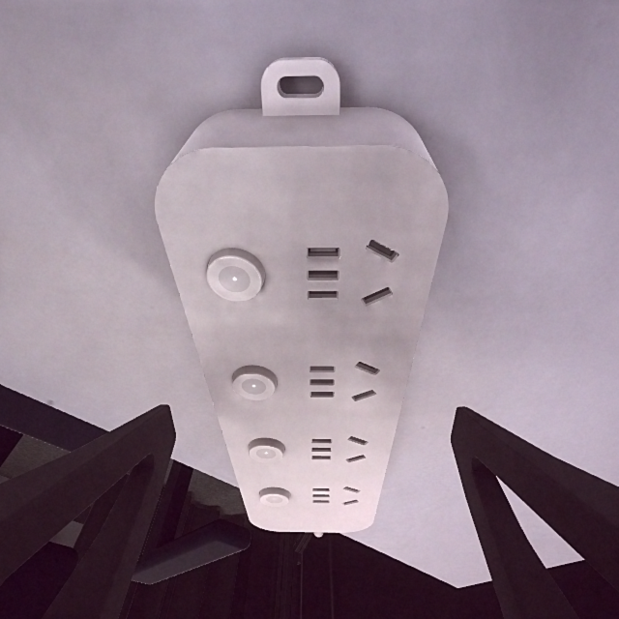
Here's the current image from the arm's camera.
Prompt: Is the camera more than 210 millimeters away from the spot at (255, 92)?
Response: No.

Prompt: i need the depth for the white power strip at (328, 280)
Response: ~90 millimeters.

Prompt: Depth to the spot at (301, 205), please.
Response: ~78 millimeters.

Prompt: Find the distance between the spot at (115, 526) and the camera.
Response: ~90 millimeters.

